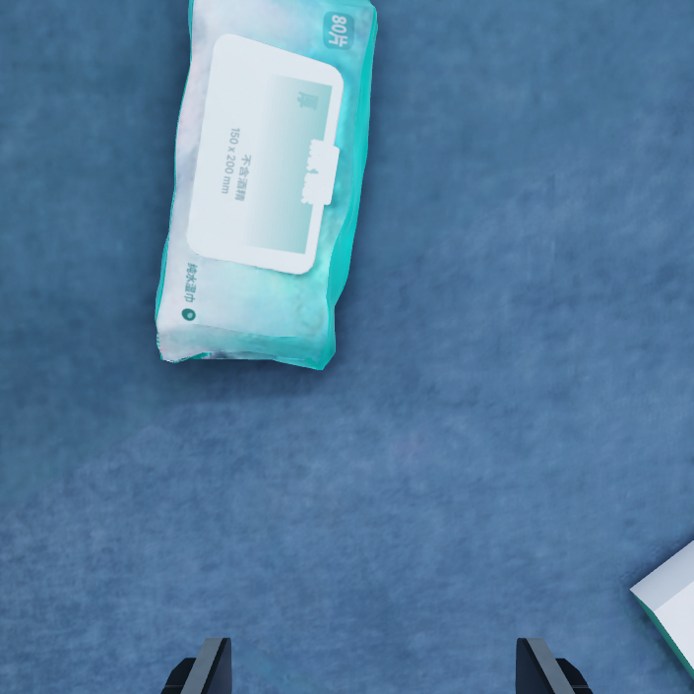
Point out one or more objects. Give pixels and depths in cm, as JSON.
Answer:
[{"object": "wipes", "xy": [274, 100], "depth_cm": 24.1}]

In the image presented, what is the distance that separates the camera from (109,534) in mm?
311

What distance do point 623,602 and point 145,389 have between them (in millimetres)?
353

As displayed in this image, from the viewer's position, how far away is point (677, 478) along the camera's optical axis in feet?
1.107

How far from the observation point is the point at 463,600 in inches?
13.22

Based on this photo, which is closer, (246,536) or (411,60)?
(411,60)

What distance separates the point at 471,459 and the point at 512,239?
143mm

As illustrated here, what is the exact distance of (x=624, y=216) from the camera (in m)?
0.312

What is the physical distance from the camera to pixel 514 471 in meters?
0.327

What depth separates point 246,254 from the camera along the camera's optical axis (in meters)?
0.248

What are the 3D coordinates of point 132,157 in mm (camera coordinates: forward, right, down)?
(286, -123, -109)

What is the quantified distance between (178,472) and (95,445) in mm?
52

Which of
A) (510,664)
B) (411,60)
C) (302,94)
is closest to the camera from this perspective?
(302,94)

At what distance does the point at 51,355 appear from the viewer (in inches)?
11.63

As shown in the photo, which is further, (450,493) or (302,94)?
(450,493)

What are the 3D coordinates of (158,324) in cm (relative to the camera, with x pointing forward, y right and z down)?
(25.2, -9.5, -1.2)

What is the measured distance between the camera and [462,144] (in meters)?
0.299

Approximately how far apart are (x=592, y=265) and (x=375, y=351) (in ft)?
0.490
